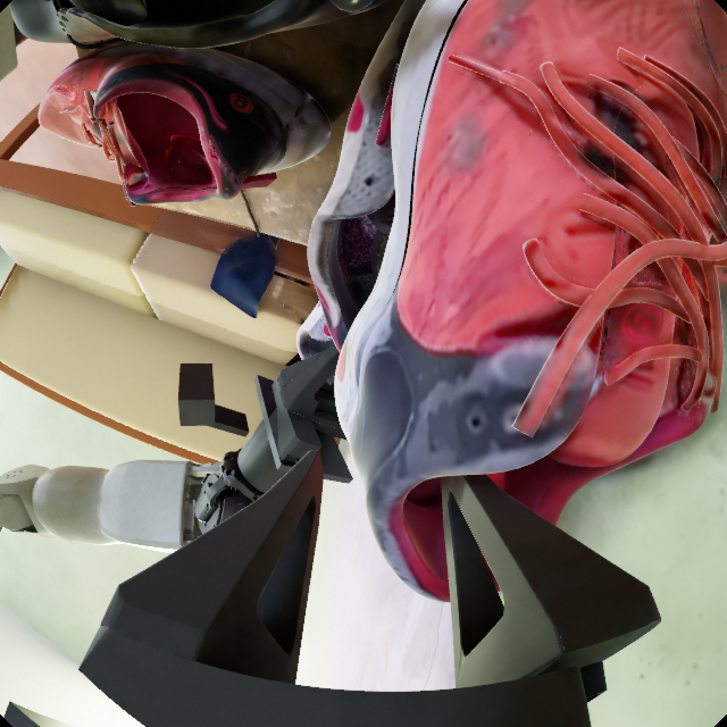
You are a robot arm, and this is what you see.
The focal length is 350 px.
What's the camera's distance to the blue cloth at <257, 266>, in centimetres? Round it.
83
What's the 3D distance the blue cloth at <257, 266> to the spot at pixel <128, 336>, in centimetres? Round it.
69
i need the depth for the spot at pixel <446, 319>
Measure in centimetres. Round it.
8
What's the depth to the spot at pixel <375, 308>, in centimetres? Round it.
12
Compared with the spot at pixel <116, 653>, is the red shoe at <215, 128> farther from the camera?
yep
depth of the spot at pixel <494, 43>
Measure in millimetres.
61
